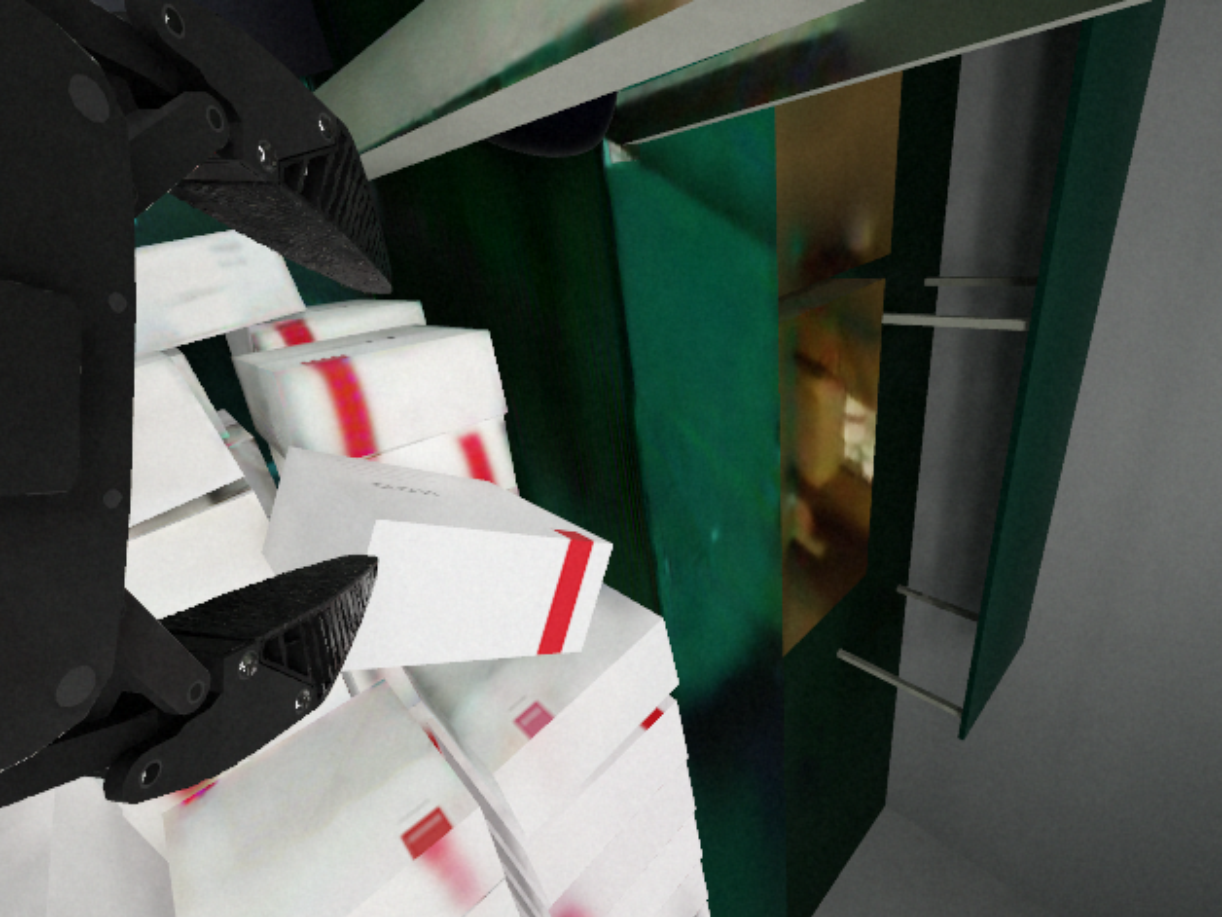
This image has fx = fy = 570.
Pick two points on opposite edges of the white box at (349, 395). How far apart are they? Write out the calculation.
True size: about 16.8 cm
Endpoints: (251, 414), (497, 369)
Apparent size = sqrt((497 - 251)^2 + (414 - 369)^2) = 250 px
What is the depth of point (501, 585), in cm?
26.0
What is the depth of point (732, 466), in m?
1.059
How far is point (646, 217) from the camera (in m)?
0.782
